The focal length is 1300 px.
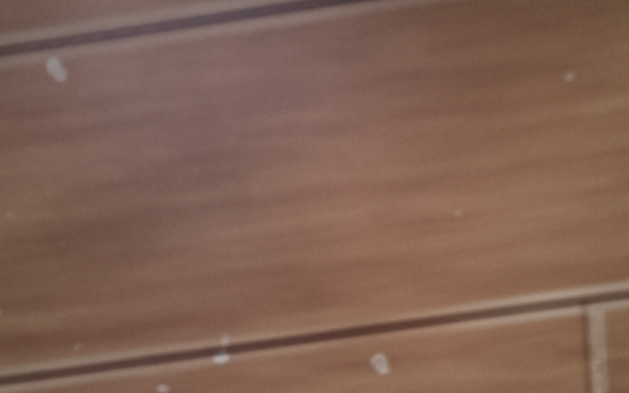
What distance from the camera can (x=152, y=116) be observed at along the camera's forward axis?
1.698 ft

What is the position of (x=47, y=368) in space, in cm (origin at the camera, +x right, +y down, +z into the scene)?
(-11.7, 7.6, 57.1)

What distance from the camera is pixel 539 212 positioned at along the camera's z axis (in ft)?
1.79

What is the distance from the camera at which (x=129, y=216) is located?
0.54 metres

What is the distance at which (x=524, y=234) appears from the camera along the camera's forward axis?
549 mm

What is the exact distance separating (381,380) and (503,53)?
0.16 metres

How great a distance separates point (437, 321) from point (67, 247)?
16.2 centimetres

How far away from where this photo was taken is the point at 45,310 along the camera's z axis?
0.56m

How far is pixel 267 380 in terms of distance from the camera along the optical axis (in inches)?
22.78

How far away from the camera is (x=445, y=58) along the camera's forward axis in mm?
511

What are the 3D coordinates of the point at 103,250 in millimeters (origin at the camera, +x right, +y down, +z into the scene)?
(-89, 23, 545)

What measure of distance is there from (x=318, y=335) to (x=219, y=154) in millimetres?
97

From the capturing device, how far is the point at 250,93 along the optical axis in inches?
20.27

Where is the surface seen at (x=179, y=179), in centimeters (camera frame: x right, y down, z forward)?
(-5.5, -0.7, 53.1)

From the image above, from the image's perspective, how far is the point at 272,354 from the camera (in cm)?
57.2

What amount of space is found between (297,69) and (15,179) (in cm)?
12.4
